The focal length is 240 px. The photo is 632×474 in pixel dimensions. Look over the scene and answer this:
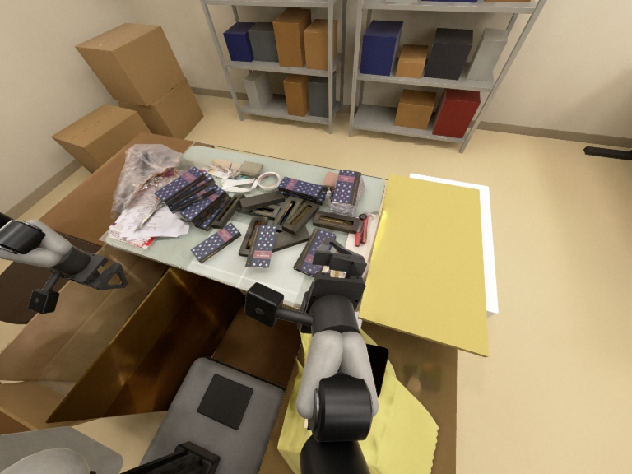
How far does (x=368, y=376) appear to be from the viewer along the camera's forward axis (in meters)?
0.248

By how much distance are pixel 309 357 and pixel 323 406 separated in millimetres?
46

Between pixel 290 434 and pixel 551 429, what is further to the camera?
pixel 551 429

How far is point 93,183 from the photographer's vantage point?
4.958ft

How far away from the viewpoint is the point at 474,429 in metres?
1.089

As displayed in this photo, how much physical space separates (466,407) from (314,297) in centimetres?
132.5

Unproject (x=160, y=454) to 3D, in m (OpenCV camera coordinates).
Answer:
(-0.618, 0.863, 0.943)

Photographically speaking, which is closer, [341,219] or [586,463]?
[341,219]

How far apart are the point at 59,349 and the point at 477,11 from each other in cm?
264.8

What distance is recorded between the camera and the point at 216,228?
872 millimetres

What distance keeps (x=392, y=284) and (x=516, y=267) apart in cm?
130.7

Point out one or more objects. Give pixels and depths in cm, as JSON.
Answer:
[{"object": "blue floral box", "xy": [266, 246], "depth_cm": 80.1}, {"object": "dark gray tray box", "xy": [243, 248], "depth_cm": 80.9}]

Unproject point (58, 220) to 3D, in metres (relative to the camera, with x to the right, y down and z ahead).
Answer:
(-1.469, -0.096, 1.358)

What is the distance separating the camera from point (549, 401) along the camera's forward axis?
1.129m

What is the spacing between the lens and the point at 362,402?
8.85 inches

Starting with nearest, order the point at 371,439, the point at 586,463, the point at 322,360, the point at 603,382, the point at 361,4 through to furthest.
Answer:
the point at 322,360
the point at 371,439
the point at 586,463
the point at 603,382
the point at 361,4

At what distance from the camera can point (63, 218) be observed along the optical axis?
1363mm

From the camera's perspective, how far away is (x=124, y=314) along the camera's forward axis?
111.4 cm
